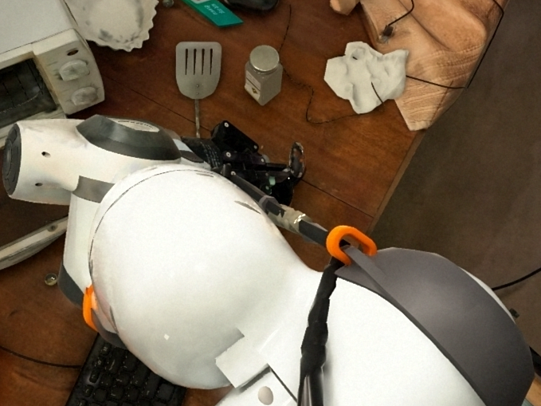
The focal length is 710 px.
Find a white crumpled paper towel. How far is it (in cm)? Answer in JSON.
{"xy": [354, 82], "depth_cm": 113.1}
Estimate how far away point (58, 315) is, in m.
0.98
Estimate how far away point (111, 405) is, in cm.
92.8
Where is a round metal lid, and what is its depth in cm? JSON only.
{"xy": [264, 53], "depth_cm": 103.0}
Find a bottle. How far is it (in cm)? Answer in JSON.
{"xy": [268, 82], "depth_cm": 105.4}
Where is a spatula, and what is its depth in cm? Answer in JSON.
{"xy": [194, 85], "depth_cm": 110.3}
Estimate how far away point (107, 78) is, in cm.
110.3
